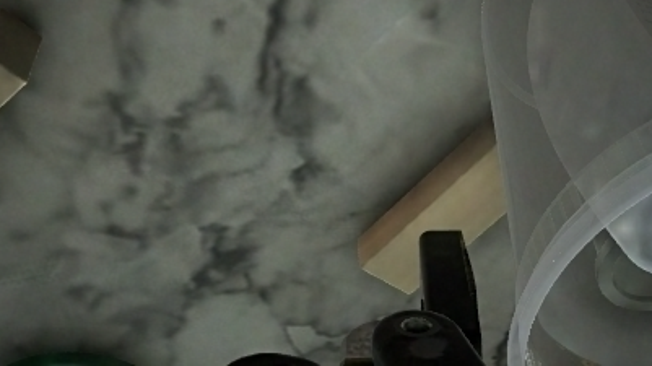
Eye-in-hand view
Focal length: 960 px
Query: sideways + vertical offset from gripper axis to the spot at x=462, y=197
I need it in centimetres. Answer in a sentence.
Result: To line the gripper up with the spot at x=462, y=197 in its own frame, it should move 0.4 centimetres to the left and 4.9 centimetres down.
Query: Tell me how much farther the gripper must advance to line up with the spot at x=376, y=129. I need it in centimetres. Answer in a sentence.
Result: Only counting the approach direction, the spot at x=376, y=129 is forward of the fingertip plane by 16.7 centimetres.
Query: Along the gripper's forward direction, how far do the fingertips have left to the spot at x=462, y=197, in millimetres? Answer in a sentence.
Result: Projected onto the approach axis, the distance from the fingertips to the spot at x=462, y=197 comes to 161 millimetres.
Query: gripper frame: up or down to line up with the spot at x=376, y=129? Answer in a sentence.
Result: To aim directly at the spot at x=376, y=129, the end effector must shift, in its own frame, down.
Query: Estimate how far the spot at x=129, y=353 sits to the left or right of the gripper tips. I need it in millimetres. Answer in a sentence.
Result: The TCP must translate sideways to align with the spot at x=129, y=353, by 136 millimetres to the left.
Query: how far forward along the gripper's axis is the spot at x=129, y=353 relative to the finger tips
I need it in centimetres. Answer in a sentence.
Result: The axial distance from the jaws to the spot at x=129, y=353 is 19.7 centimetres.
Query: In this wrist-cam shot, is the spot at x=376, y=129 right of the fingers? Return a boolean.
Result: False
